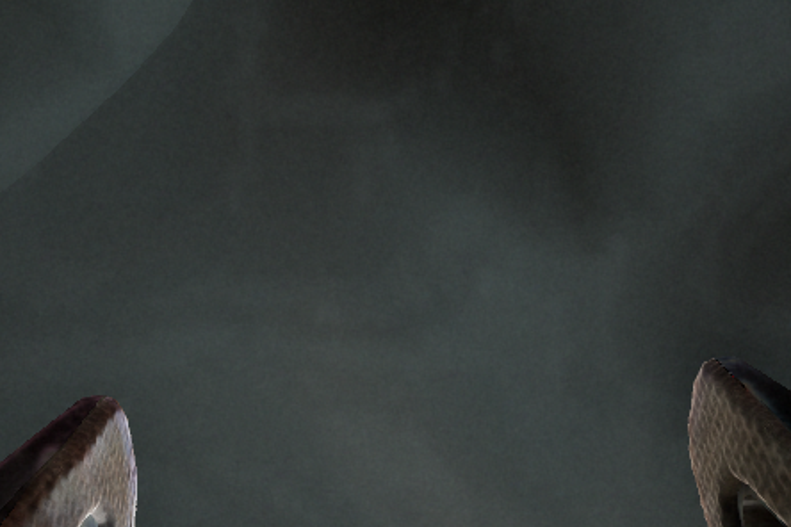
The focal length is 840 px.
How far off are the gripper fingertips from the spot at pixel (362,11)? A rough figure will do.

About 5 centimetres.

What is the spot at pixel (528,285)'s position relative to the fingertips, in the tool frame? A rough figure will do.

2 centimetres right, then 1 centimetre up, then 2 centimetres forward.

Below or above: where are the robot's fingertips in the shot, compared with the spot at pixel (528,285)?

In the shot, the robot's fingertips are below the spot at pixel (528,285).

